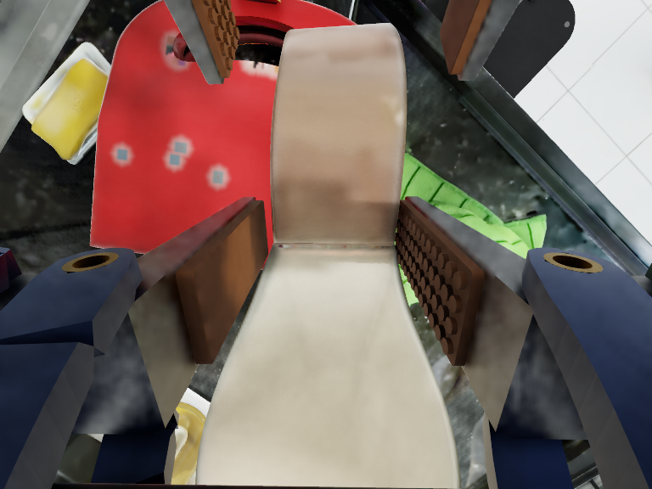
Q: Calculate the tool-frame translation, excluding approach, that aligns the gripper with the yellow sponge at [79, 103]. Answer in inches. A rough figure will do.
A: 9 in left / 2 in up
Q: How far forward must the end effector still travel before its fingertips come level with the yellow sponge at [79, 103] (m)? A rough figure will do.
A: approximately 0.19 m
